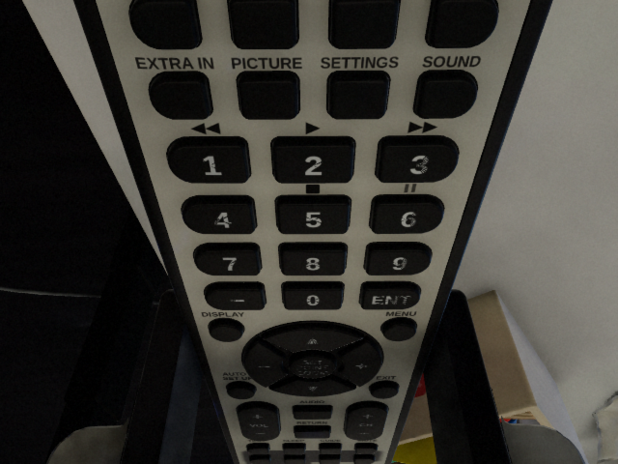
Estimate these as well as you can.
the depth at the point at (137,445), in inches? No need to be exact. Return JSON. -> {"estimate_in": 3}
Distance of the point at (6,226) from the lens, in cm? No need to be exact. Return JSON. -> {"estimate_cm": 124}
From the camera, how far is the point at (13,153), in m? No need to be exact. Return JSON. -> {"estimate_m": 1.08}
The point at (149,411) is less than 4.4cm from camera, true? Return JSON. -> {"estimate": false}
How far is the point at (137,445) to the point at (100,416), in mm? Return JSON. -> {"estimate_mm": 613}
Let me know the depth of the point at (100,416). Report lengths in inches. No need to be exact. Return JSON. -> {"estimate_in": 24}
